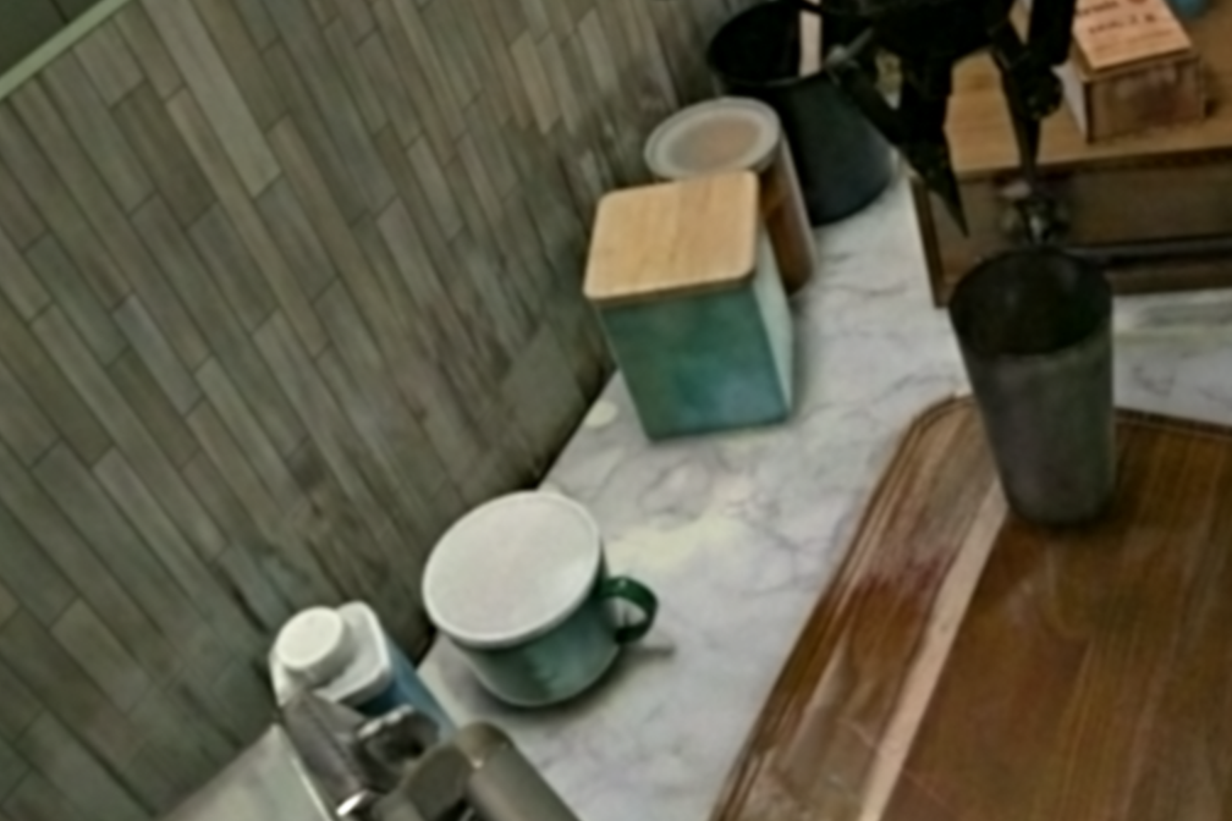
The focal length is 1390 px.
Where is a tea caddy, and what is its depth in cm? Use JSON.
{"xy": [1122, 107], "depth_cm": 92.2}
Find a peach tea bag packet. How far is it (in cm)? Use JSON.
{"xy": [1126, 26], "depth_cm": 93.2}
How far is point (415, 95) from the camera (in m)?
0.854
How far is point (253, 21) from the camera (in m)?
0.736
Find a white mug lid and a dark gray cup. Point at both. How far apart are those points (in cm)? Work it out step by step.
White mug lid: at (544, 537), depth: about 85.2 cm
Dark gray cup: at (1021, 325), depth: about 83.6 cm
Gap in the image plane: about 31.8 cm
Depth gap = 85.2 - 83.6 = 1.6 cm
Straight-line distance = sqrt(gap in the image plane^2 + depth gap^2) = sqrt(31.8^2 + 1.6^2) = 31.8 cm
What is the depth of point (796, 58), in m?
1.211
